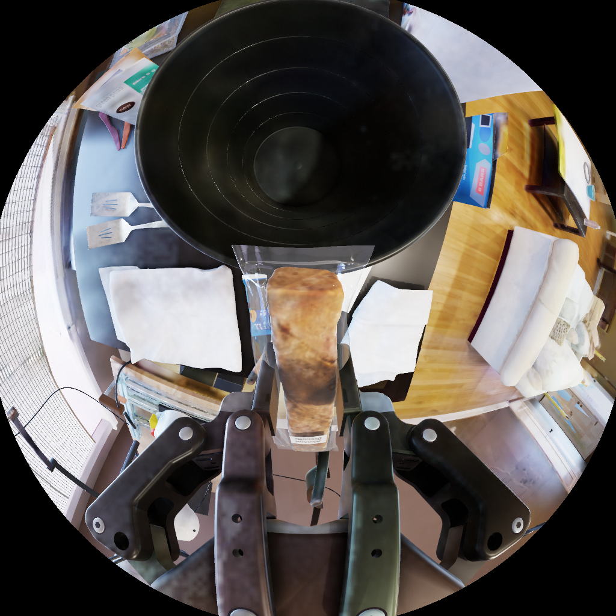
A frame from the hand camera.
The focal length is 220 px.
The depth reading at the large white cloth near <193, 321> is 44.8 centimetres.
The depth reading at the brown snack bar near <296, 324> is 6.9 centimetres.
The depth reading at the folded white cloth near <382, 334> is 47.7 centimetres.
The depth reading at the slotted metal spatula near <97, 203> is 28.1 centimetres.
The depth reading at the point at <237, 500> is 3.6 centimetres.
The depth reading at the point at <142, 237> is 37.2 centimetres.
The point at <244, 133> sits 25.5 centimetres from the camera.
